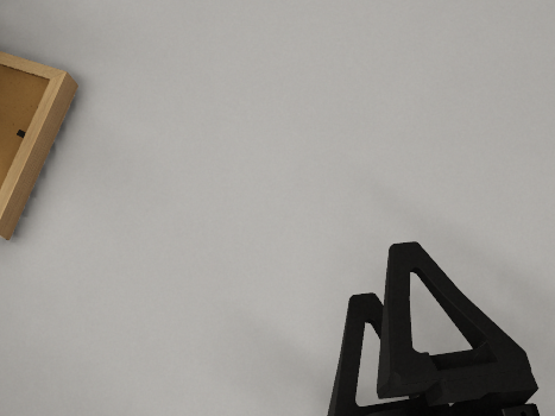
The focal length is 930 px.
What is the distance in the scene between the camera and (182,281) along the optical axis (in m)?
0.613

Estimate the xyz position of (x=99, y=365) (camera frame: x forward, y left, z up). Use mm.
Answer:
(604, 116, -102)

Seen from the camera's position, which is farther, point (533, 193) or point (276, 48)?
point (276, 48)

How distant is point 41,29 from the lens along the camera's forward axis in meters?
0.680

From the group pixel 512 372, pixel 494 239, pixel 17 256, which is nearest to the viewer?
pixel 512 372

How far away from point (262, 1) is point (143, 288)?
220 mm

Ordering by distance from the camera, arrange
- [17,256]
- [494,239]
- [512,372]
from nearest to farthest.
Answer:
1. [512,372]
2. [494,239]
3. [17,256]

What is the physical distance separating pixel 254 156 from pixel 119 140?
97 millimetres

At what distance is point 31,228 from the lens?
0.637 metres

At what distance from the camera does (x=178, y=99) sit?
0.650 metres

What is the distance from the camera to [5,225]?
2.027 ft

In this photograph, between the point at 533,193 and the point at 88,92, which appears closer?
the point at 533,193

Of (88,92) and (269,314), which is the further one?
(88,92)

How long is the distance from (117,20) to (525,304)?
347mm

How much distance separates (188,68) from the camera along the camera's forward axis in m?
0.656

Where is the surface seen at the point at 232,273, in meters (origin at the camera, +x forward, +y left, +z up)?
(0.610, 0.030, -0.043)

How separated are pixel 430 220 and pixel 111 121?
0.232 metres

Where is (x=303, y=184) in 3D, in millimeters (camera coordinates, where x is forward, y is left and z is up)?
(621, -17, 15)

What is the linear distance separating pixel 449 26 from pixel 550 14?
68 millimetres

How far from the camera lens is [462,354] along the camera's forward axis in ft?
1.352

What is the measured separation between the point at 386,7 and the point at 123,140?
20.6 cm

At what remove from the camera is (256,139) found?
63.4cm

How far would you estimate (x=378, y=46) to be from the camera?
642 millimetres
